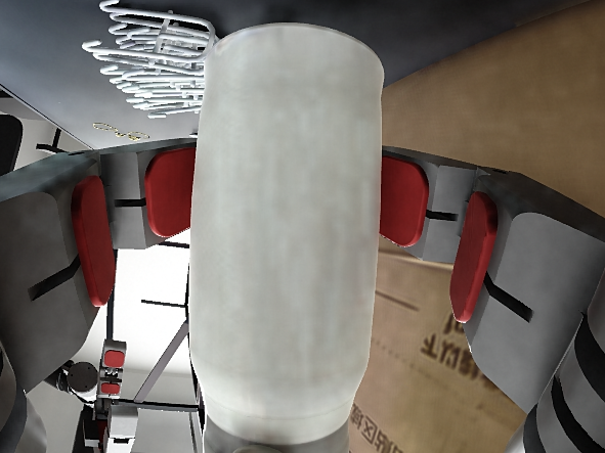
Question: Judging from the image, how far is the white thermos bottle at column 292, row 291 from point column 167, row 111? Measure in centimeters. No need to be exact.
Answer: 20

Question: Does the white thermos bottle at column 292, row 291 or point column 491, row 104 sit farther from the camera?
Answer: point column 491, row 104

Question: What's the distance from my viewpoint to point column 449, row 142? Measure in centimeters. No need to be exact.
Answer: 16

Question: What distance is point column 167, row 111 from the camera at? Measure in centimeters. No need to be exact.
Answer: 22

Question: Could you check which is nearer to the camera, point column 227, row 438 or point column 414, row 389?
Answer: point column 227, row 438

